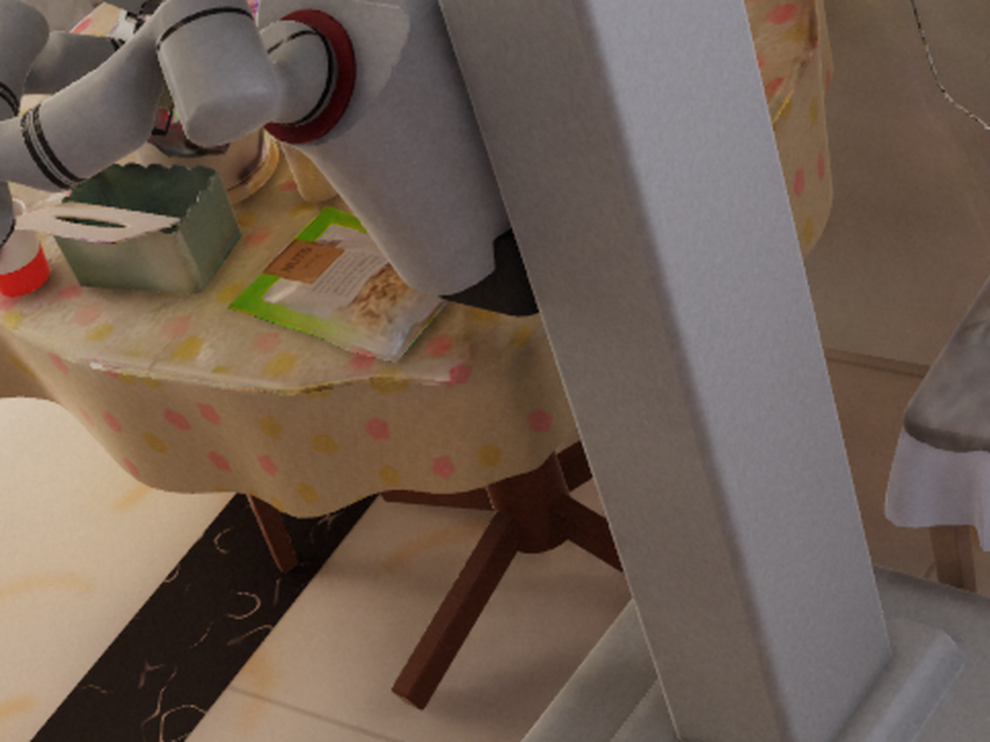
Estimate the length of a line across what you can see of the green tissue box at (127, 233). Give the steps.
True size ≈ 13.9 cm
Endpoints: (124, 288), (132, 162)
Size in the image = √((132 - 124)² + (288 - 162)²) = 126 px
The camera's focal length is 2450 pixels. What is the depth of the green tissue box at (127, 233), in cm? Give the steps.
Distance from the camera = focal length × true size / size in the image = 2450 × 13.9 / 126 = 270.3 cm
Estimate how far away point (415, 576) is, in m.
3.313
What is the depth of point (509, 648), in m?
3.165
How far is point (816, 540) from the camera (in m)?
2.318
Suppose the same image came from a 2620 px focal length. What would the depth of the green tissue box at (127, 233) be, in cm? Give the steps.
Distance from the camera = focal length × true size / size in the image = 2620 × 13.9 / 126 = 289.0 cm
